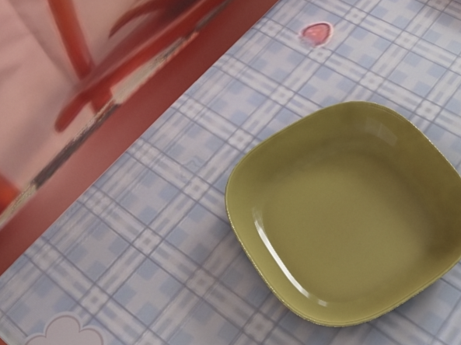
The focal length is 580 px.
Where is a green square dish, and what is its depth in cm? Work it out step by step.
Position in the image: (369, 187)
Opposite edges: (258, 271), (439, 150)
Size in pixels = √((439 - 258)² + (271 - 150)²) = 218 px
True size ≈ 14.6 cm
Depth = focal length × true size / size in pixels = 580 × 14.6 / 218 = 38.8 cm
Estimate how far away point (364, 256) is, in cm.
38.4
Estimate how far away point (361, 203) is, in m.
0.40
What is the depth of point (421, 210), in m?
0.40
